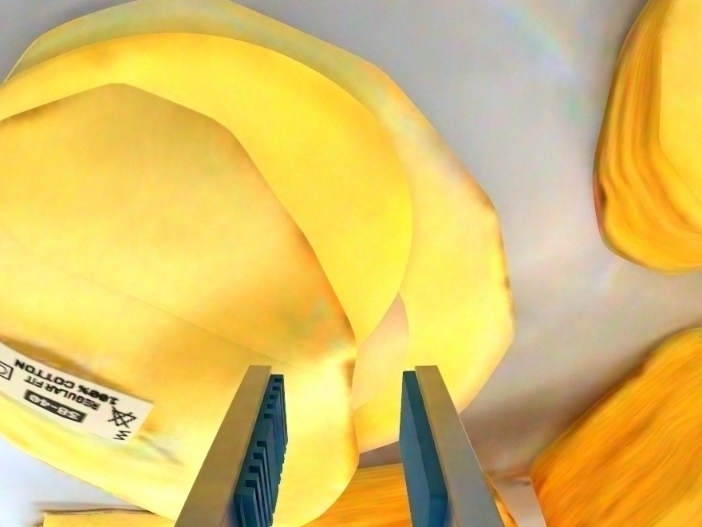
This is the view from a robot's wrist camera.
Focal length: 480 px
Distance from point (317, 104) to point (417, 289)? Answer in inches.
=> 2.4
How far does point (442, 275) lie from the point of view of this shot? Answer in inches.
=> 5.6
Does point (253, 442) lie farther from the camera than point (695, 261)? Reply YES or NO.
=> NO
What's the camera's distance to point (413, 517)? Answer in inches.
=> 3.5
the depth at point (64, 89)? Answer in inches.
=> 4.2
Checking: how far is point (417, 289) from my camera right now? Answer in inches.
=> 5.6
how far away is point (317, 104) from the camera in this shot
Answer in inches.
=> 4.5
